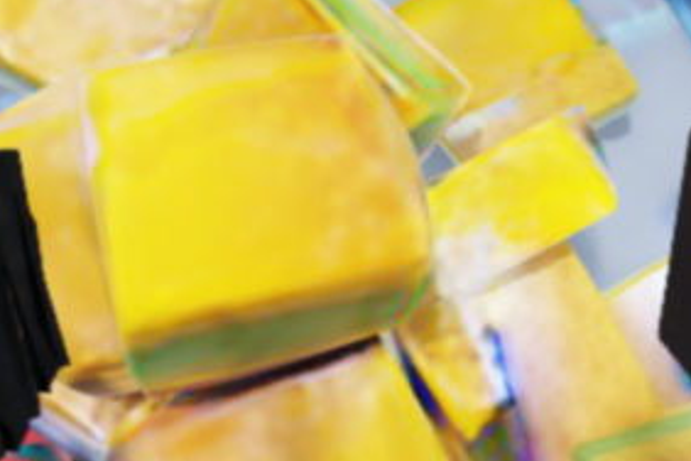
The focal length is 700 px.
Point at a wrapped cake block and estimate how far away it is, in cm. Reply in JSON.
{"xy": [258, 163], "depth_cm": 15.6}
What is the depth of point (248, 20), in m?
0.22
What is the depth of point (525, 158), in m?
0.20
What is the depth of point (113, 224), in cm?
14.7
